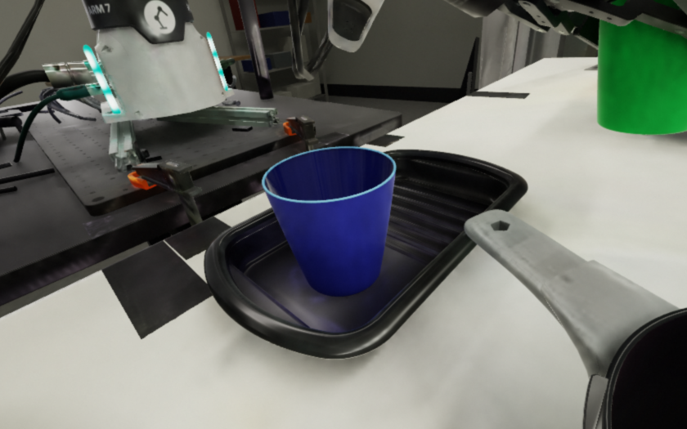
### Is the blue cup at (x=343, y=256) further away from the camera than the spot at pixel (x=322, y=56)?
no

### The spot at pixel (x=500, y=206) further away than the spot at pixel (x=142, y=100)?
no

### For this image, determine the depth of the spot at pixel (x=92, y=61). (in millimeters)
approx. 399 millimetres

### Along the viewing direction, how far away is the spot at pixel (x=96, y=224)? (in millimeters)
approx. 314 millimetres

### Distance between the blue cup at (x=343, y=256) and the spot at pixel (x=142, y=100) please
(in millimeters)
approx. 392 millimetres

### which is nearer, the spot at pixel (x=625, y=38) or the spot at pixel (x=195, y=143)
the spot at pixel (x=625, y=38)

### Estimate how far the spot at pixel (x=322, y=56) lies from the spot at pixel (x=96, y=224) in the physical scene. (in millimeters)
approx. 265 millimetres

